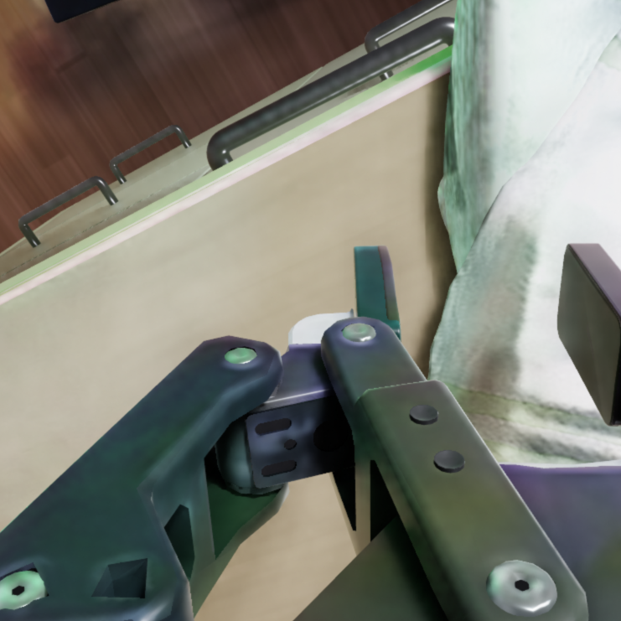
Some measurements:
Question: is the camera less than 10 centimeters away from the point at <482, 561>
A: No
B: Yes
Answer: B

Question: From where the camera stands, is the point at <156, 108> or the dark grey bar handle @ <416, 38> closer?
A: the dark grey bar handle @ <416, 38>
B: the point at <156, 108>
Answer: A

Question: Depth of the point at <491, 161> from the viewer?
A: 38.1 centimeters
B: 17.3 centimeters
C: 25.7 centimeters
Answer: B

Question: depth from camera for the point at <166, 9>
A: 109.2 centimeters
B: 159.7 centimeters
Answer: A

